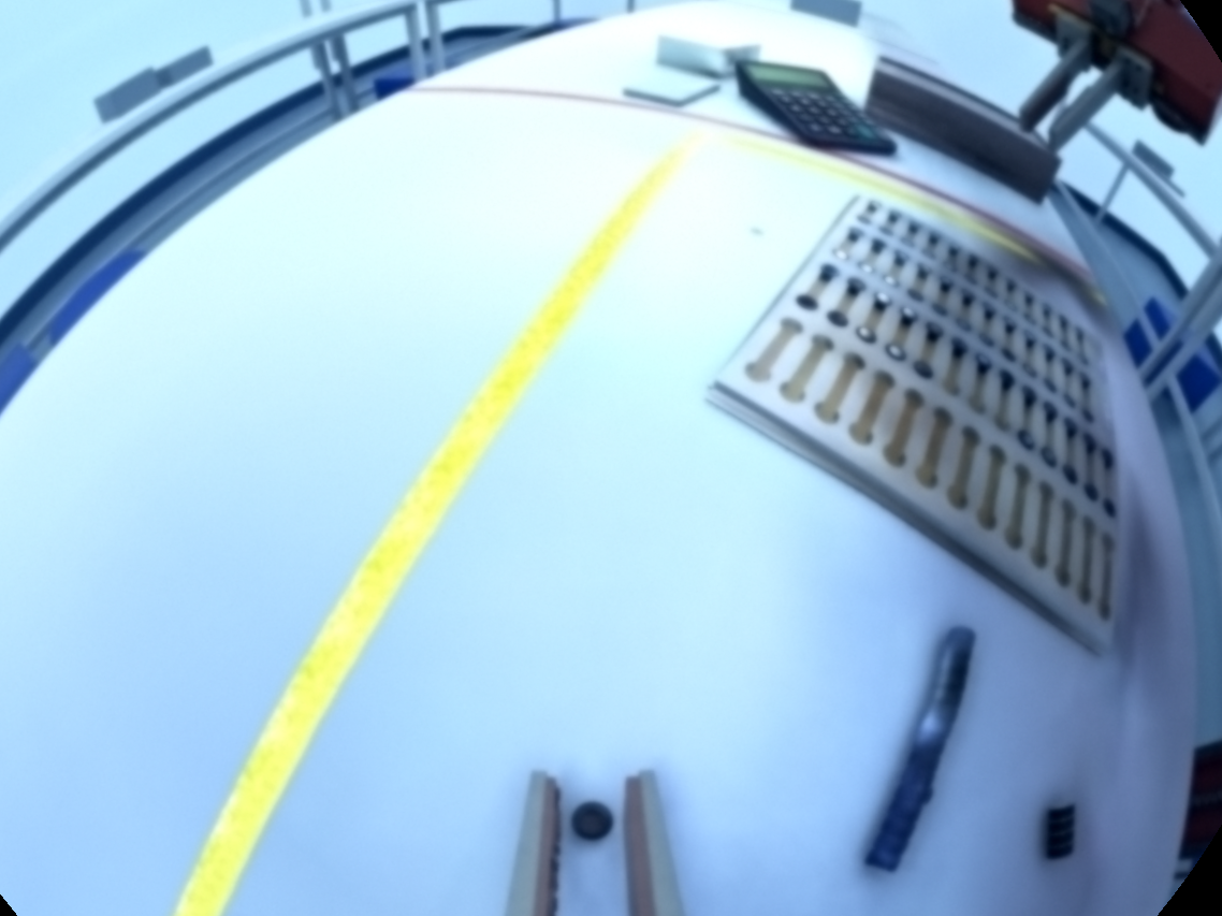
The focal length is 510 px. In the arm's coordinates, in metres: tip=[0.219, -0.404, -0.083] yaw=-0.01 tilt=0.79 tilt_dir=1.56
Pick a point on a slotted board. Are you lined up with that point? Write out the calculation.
Slotted board: pixel (904, 418)
Spot straight below the gripper: (591, 795)
Offset right in the image ≈ 0.132 m
Offset up in the image ≈ 0.127 m
Image right, in the arm's axes = (cos(yaw), sin(yaw)) = (cos(-0.01), sin(-0.01)) = (1.000, -0.010)
Image up, in the arm's axes = (-sin(yaw), cos(yaw)) = (0.010, 1.000)
Move = offset right × image right + offset up × image up = 0.132 × (1.000, -0.010) + 0.127 × (0.010, 1.000) = (0.133, 0.126) m
Goal = tip + move = (0.219, -0.404) + (0.133, 0.126) = (0.352, -0.278) m
Distance to move = √(0.133² + 0.126²) = 0.183 m
Lined up (within 0.02 m)? 0.183 ≥ 0.02, so no
